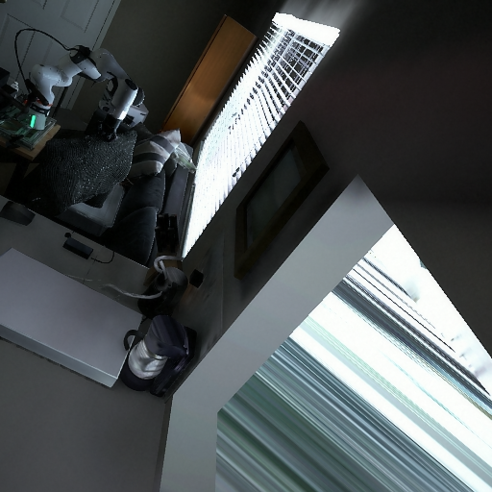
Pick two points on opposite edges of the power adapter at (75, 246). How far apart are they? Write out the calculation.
Real span ~ 10.7 cm
Edges: (65, 241), (90, 254)
Span in the image = sqrt((90 - 65)**2 + (254 - 241)**2) = 28 px
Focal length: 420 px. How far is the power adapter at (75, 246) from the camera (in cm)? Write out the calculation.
Depth = focal length * real span / span in the image = 420 * 10.7 / 28 = 160.5 cm
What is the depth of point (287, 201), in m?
1.201
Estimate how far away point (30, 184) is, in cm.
271.2
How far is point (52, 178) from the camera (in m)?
1.992
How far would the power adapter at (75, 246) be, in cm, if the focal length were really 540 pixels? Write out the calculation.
Depth = focal length * real span / span in the image = 540 * 10.7 / 28 = 206.4 cm
